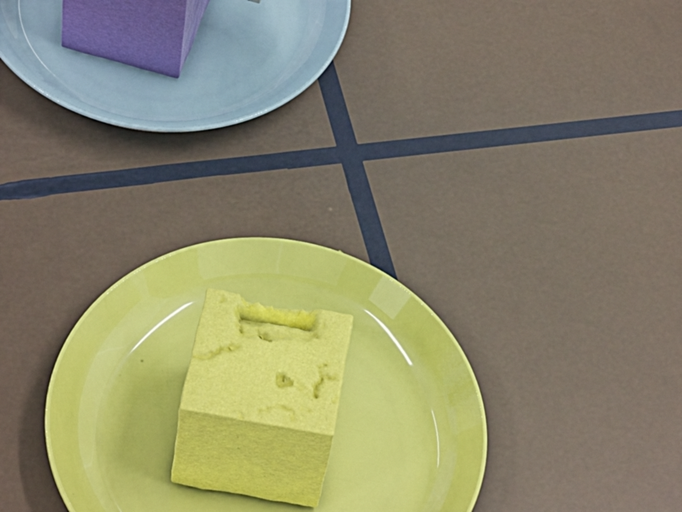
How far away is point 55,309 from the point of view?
0.824 metres

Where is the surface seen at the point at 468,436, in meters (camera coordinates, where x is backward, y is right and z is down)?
(-0.794, 0.054, 0.076)

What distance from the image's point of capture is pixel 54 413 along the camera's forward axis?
771 mm

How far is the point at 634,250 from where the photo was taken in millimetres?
883

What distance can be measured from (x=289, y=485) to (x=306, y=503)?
0.016 m

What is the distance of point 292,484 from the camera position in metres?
0.762

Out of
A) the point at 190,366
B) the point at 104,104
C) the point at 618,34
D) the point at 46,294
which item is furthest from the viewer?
the point at 618,34

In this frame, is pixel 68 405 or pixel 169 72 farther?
pixel 169 72

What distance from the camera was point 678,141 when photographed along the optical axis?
0.925m

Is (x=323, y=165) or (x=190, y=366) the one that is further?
(x=323, y=165)

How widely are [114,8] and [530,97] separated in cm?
21.1

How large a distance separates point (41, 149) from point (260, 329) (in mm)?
177

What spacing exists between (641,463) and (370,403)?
121mm

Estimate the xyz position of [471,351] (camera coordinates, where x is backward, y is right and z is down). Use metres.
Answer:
(-0.838, 0.058, 0.043)

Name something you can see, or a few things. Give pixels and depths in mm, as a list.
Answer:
- yellow block (264, 357): 746 mm

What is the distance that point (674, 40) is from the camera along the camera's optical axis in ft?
3.165

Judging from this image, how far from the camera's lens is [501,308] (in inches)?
33.63

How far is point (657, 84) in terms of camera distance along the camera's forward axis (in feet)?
3.103
